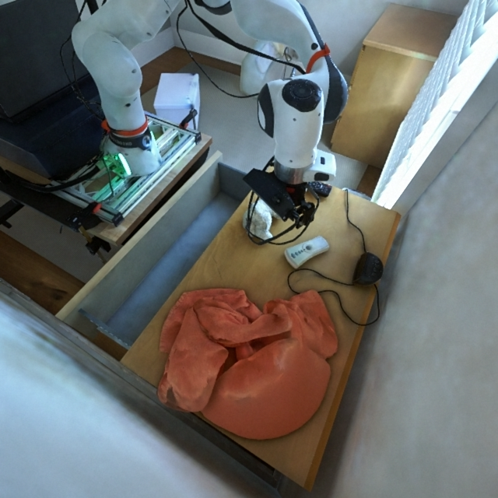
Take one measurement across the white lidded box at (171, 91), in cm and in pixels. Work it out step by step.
True size ≈ 31.6 cm
Edges: (157, 91), (197, 91)
Size in pixels = 197 - 157 = 40 px
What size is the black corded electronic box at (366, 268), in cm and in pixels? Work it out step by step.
True size ≈ 7.5 cm
Edges: (355, 265), (382, 274)
Size in pixels = √((382 - 355)² + (274 - 265)²) = 28 px
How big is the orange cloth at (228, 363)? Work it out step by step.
True size ≈ 36.2 cm
Edges: (165, 363), (329, 364)
Size in pixels = √((329 - 165)² + (364 - 363)²) = 164 px
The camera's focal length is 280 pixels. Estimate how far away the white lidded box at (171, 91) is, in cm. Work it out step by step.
Distance from the camera = focal length × true size / size in pixels = 280 × 31.6 / 40 = 221.2 cm
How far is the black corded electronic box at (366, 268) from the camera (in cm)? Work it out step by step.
Distance from the camera = focal length × true size / size in pixels = 280 × 7.5 / 28 = 75.0 cm
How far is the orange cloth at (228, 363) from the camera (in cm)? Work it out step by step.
Distance from the camera = focal length × true size / size in pixels = 280 × 36.2 / 164 = 61.8 cm
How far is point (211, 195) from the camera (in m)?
1.205
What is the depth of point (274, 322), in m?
0.565
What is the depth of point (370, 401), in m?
0.568
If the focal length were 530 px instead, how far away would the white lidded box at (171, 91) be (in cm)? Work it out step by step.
Distance from the camera = focal length × true size / size in pixels = 530 × 31.6 / 40 = 418.7 cm
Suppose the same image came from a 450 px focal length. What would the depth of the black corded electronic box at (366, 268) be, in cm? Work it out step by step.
Distance from the camera = focal length × true size / size in pixels = 450 × 7.5 / 28 = 120.5 cm
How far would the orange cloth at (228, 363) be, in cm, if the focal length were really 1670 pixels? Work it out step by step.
Distance from the camera = focal length × true size / size in pixels = 1670 × 36.2 / 164 = 368.6 cm
